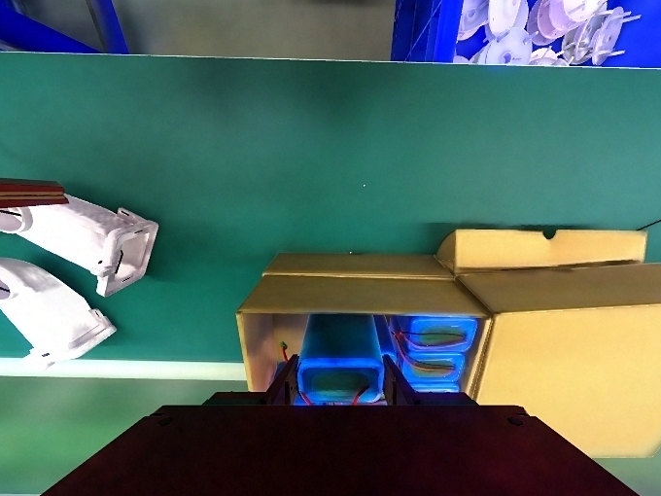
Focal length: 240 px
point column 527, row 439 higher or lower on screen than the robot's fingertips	lower
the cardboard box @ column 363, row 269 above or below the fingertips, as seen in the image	above
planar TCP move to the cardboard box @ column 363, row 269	right by 0.025 m and up by 0.072 m
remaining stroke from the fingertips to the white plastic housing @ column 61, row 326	0.145 m
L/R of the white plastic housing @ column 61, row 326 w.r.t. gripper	left
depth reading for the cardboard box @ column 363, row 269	0.270 m
